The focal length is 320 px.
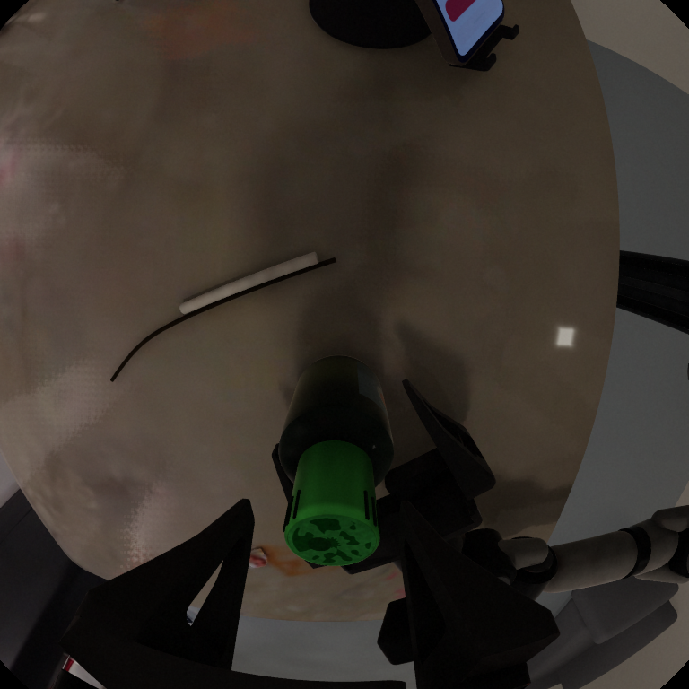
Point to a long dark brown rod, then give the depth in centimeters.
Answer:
(191, 315), 21.2 centimeters

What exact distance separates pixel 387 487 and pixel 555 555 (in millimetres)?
199

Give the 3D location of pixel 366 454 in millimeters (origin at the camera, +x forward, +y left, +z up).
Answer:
(145, -10, -51)

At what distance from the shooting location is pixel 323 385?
0.174 meters

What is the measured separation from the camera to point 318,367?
204 millimetres

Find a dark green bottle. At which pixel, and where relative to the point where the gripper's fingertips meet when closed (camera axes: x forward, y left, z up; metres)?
[325,390], offset (0.052, 0.002, 0.042)

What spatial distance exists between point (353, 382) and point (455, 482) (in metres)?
0.116

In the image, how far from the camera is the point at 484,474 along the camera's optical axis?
161 mm

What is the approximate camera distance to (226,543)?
8.5cm

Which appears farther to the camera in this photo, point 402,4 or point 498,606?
point 402,4

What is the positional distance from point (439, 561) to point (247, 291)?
0.621 ft

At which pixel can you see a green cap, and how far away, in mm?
(314, 514), 101 mm

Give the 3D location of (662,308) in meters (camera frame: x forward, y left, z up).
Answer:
(0.306, -0.467, 0.053)

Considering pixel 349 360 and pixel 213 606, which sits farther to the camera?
pixel 349 360

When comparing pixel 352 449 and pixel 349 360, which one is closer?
pixel 352 449

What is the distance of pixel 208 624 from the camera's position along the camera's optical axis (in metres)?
0.073

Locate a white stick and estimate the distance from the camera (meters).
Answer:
[216, 296], 0.204 meters

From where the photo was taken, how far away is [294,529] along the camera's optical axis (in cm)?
10.4

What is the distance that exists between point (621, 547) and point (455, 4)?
0.476m

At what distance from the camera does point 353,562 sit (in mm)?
110

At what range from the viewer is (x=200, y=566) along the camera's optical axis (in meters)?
0.066
